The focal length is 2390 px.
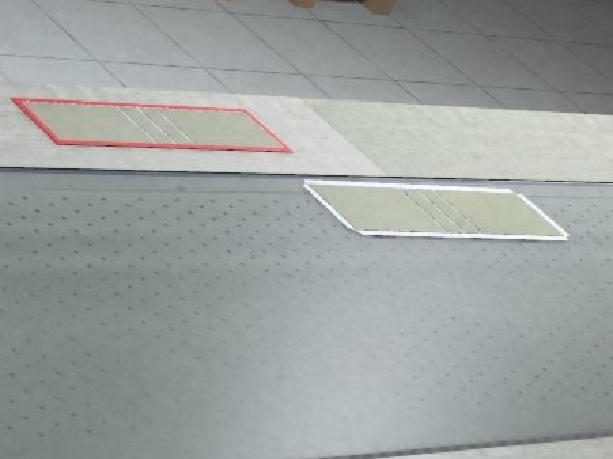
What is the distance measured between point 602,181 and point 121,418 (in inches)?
74.98

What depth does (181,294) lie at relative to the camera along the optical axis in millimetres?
3783

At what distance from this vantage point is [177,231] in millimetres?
3983

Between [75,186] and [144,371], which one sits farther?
[75,186]

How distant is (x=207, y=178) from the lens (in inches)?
166.34

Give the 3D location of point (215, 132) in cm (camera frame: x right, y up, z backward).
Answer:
(-16.8, 18.0, -441.8)

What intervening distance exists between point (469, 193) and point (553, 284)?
0.321 meters

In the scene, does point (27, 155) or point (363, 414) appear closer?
point (363, 414)

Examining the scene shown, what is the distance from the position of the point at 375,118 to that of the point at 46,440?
5.692ft

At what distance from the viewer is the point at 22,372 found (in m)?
3.369

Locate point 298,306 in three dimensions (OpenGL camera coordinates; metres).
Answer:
(-0.013, -0.126, -3.907)

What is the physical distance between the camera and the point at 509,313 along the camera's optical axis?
421.1cm

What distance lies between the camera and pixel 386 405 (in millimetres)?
3710

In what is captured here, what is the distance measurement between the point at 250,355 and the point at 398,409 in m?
0.247

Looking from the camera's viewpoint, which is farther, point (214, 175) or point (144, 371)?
point (214, 175)

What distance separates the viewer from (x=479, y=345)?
159.05 inches

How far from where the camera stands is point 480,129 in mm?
4999
